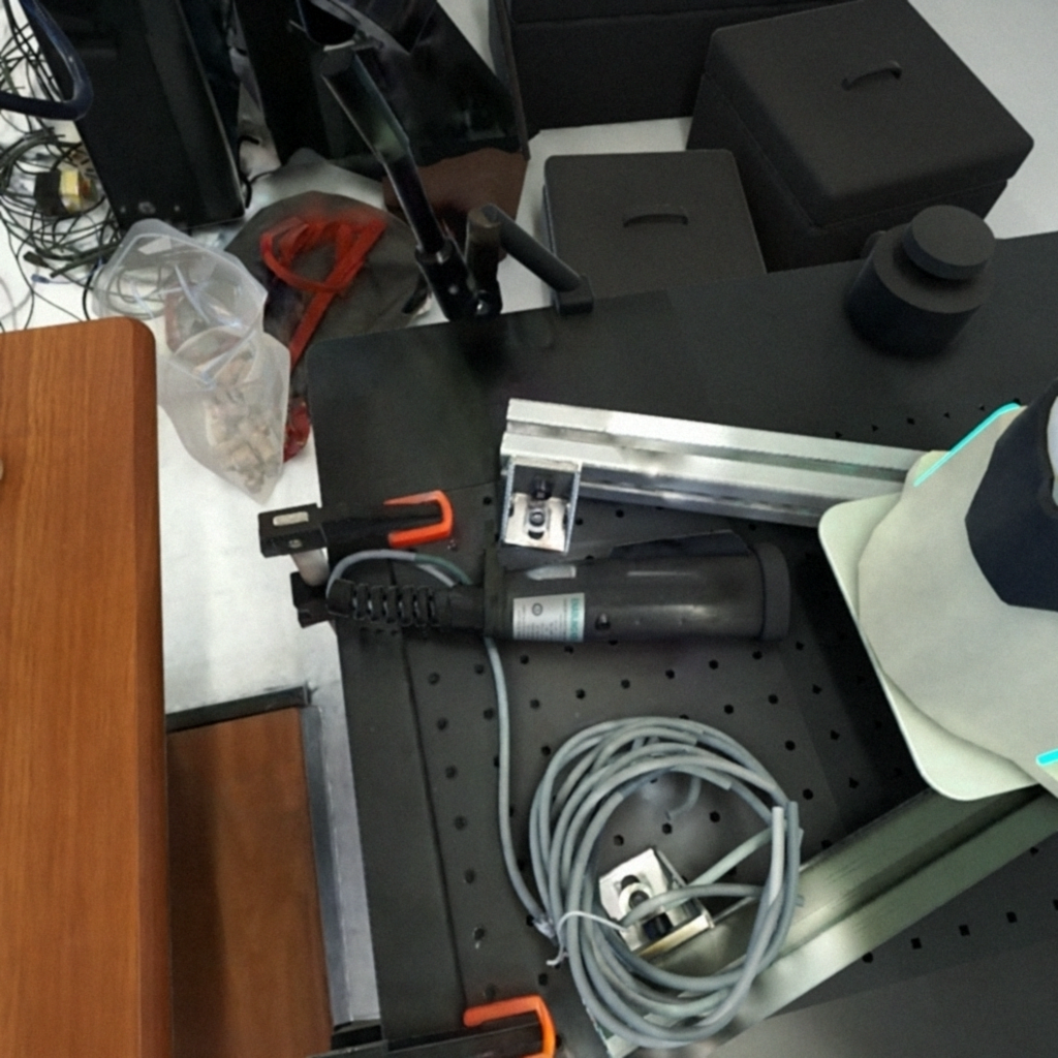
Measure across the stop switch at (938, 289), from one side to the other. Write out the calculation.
Real size ~ 7.9 cm
Opposite edges: (876, 243), (973, 316)
Size in pixels = sqrt((973 - 876)**2 + (316 - 243)**2) = 121 px
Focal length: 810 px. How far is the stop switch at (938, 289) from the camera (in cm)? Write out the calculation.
Distance = focal length * real size / size in pixels = 810 * 7.9 / 121 = 52.9 cm
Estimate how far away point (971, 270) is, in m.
0.506
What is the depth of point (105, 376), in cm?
48.1
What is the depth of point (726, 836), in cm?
40.8
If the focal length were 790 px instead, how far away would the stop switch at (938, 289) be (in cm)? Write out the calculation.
Distance = focal length * real size / size in pixels = 790 * 7.9 / 121 = 51.6 cm
